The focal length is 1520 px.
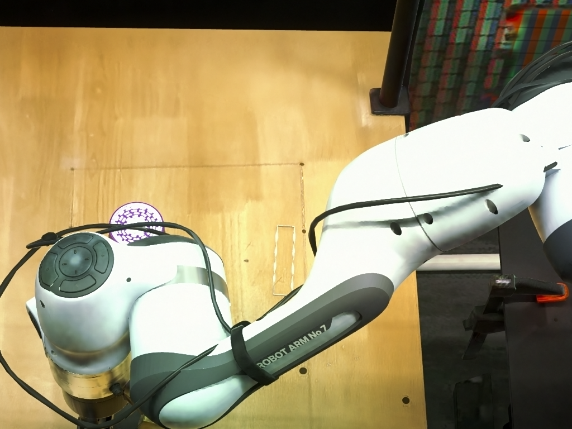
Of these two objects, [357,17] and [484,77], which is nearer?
[357,17]

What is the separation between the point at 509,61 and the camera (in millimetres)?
2650

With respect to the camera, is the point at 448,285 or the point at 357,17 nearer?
the point at 357,17

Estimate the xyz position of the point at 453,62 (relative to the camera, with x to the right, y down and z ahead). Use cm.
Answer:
(29.3, -26.5, 265.0)

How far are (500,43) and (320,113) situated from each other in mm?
643

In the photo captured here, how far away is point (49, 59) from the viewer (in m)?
2.093

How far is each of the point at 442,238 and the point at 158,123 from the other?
81.7 cm

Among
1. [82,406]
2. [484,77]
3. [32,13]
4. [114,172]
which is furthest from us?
[484,77]

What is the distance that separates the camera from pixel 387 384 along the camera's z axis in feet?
6.182

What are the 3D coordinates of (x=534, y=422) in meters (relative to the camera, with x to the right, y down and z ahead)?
(0.310, 0.259, 1.889)

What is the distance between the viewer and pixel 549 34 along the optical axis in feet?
8.481

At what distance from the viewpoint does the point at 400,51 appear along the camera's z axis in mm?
1960

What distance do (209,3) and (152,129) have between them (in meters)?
0.280

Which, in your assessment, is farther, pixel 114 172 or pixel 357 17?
pixel 357 17

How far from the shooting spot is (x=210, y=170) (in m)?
2.020

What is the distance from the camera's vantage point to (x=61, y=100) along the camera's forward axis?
81.18 inches

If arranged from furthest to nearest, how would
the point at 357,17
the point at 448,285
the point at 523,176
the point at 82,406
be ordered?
the point at 448,285 > the point at 357,17 > the point at 82,406 > the point at 523,176

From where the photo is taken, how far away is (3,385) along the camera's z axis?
185.9cm

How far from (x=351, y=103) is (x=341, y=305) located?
81.0 cm

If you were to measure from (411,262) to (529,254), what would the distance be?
0.708 m

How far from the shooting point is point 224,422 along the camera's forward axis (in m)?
1.850

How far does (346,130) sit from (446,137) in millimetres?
769

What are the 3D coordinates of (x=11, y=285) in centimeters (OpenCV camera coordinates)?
(-34.8, 9.0, 192.4)
